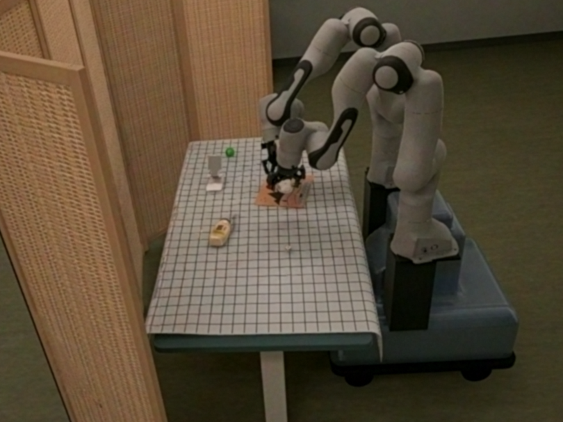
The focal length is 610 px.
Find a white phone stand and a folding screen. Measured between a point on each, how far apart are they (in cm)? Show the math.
White phone stand: at (217, 162), depth ≈ 264.1 cm
Folding screen: at (112, 96), depth ≈ 304.9 cm
Gap in the image plane ≈ 64.1 cm
Depth gap = 304.9 - 264.1 = 40.8 cm
Distance = √(gap in the image plane² + depth gap²) = √(64.1² + 40.8²) = 76.0 cm
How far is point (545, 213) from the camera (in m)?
3.456
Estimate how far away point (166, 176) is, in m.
3.499
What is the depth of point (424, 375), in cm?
261.7
